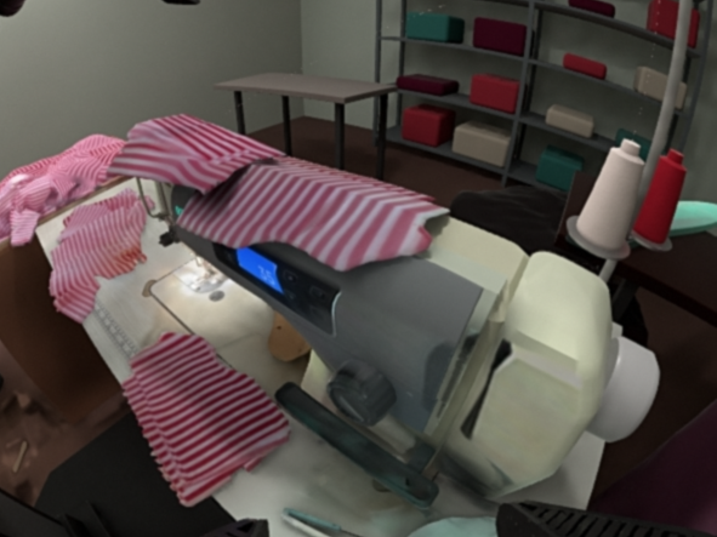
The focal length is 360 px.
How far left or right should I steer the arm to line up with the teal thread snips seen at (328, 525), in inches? 0.6 in to the left.
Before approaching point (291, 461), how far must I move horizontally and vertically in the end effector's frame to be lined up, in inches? 2.1 in to the left, 5.9 in down.
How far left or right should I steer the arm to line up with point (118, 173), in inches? 10.4 in to the left.
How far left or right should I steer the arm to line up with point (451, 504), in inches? 4.3 in to the right.
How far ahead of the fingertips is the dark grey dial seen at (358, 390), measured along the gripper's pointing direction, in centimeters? Around 18.9 cm.
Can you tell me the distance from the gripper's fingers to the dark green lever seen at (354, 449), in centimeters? Around 24.0 cm.
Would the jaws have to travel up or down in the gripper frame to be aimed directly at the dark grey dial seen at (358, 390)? Down.
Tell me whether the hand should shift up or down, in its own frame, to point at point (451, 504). Down.
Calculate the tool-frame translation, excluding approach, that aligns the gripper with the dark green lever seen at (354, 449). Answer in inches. 0.4 in to the right, 4.1 in down.
